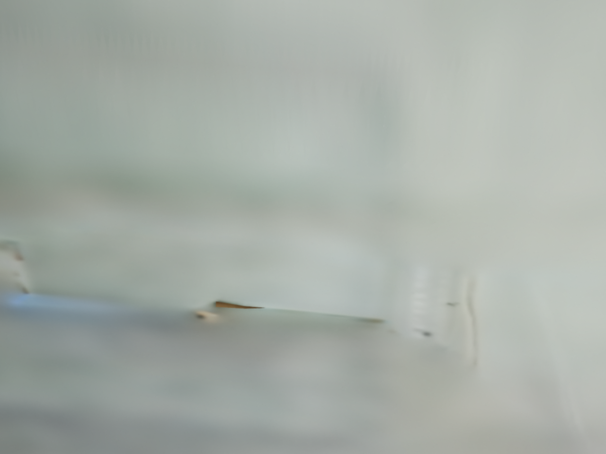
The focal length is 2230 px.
point (250,307) depth (meters): 3.94
point (236,305) depth (meters): 3.94
point (226,306) depth (meters): 3.94
